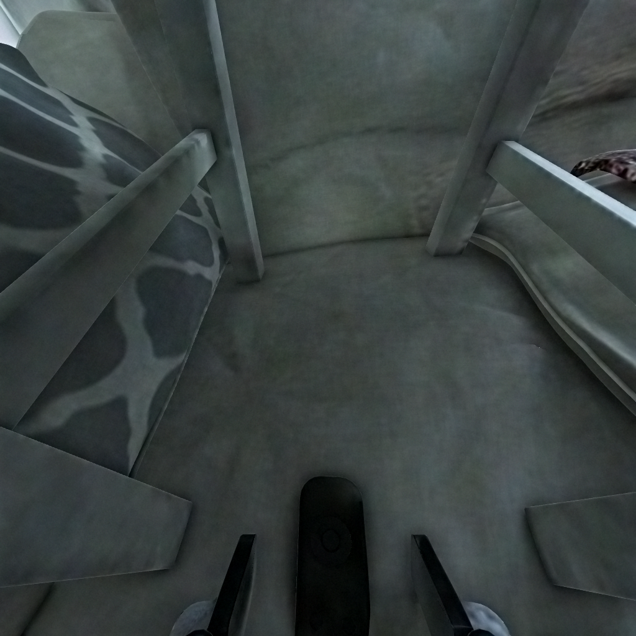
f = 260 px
(1) fingertips—the black remote located at (336,500) distance (millimeters)? Return JSON.
Solution: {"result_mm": 16}
(2) gripper-frame offset to the patterned cloth located at (617,164) (millimeters)? Return JSON. Positive means left and up and forward.
Solution: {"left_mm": -214, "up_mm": 219, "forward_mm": 70}
(3) Quick one: lateral offset from the jaws to the spot at pixel (506,233) (millimeters)? Return JSON. Positive means left.
Solution: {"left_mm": -163}
